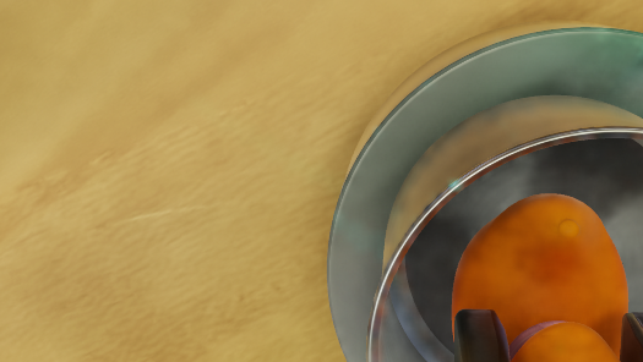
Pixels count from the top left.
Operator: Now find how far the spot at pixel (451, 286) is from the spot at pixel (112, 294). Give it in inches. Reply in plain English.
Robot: The 3D distance between the spot at pixel (112, 294) and the spot at pixel (451, 286) comes to 5.1 in.
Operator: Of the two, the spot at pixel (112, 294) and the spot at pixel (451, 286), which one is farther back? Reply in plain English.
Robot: Between the spot at pixel (112, 294) and the spot at pixel (451, 286), the object deeper in the scene is the spot at pixel (112, 294).
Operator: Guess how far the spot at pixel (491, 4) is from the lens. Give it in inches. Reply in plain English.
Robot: The range from the camera to the spot at pixel (491, 4) is 10.3 in.
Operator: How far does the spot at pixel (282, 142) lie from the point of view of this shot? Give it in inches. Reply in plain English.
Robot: The photo places the spot at pixel (282, 142) at a depth of 11.0 in.
